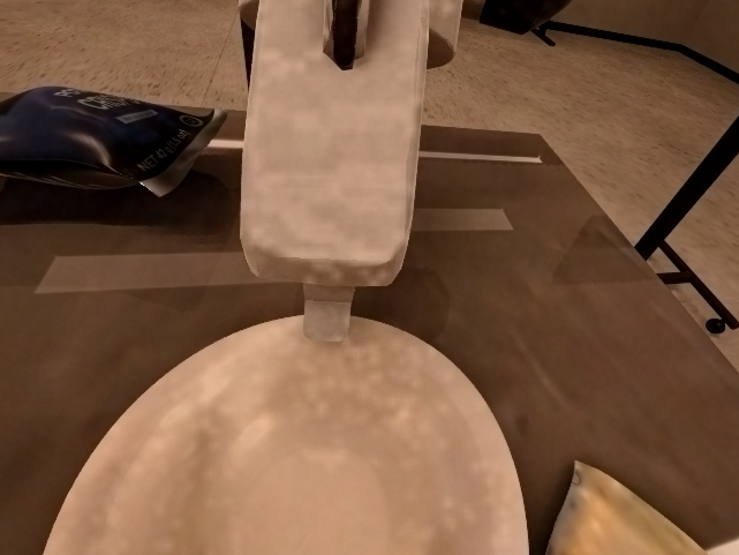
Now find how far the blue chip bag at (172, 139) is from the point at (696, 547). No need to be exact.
Close to 36cm.
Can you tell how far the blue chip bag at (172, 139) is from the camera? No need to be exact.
27cm from the camera.
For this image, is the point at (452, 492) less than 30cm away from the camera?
yes
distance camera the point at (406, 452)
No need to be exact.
That's 19cm.
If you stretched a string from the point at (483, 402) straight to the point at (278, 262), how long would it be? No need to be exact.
Straight line: 13cm.
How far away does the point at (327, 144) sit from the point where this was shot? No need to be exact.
Its depth is about 8cm.
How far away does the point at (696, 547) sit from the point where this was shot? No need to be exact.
Depth: 17cm.
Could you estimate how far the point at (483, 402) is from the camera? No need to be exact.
I'd say 17cm.
